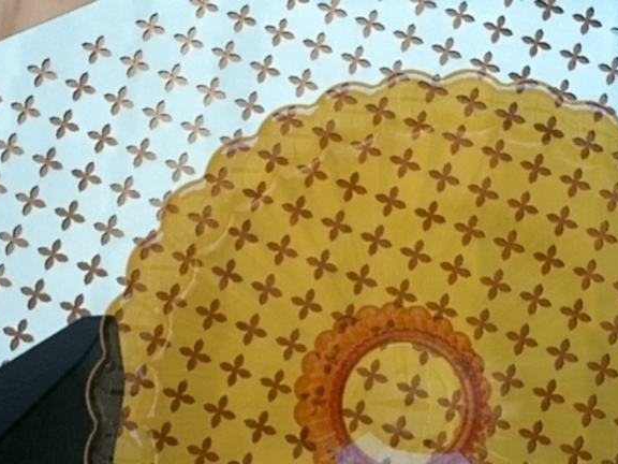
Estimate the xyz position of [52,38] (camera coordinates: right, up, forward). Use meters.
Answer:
(-0.058, 0.043, 0.211)

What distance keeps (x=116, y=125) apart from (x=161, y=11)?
0.028 meters

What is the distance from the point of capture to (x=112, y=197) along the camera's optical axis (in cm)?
20.5

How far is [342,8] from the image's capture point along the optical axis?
0.210 metres

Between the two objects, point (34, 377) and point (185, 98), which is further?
point (185, 98)

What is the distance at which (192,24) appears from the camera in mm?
211

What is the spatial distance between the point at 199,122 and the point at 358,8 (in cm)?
14.7

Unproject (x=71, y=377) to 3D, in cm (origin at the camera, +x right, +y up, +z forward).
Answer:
(-2.3, -1.4, 8.9)

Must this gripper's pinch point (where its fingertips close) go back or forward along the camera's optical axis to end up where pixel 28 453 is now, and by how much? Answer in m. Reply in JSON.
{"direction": "back", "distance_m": 0.029}

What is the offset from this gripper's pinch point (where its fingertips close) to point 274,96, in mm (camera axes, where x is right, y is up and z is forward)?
(-22, 44, 98)

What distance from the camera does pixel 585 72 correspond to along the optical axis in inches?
8.14

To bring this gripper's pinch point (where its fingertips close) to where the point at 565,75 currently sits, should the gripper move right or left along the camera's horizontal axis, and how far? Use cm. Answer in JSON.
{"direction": "right", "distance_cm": 4.4}

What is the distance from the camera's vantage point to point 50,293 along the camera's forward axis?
202mm

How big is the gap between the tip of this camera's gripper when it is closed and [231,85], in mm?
113

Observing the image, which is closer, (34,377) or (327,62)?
(34,377)

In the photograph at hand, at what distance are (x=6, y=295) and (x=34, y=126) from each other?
0.038 m

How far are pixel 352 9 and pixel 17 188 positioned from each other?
84 millimetres

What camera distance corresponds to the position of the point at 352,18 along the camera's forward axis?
210mm

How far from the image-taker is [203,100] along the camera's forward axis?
0.208 meters

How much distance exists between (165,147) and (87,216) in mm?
23

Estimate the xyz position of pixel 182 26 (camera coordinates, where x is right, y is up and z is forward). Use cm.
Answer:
(-2.8, 4.6, 21.1)

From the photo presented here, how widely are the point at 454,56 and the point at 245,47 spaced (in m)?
0.158

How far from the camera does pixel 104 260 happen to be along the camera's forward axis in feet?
0.665

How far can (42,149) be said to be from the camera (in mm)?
207

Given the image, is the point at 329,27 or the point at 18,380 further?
the point at 329,27
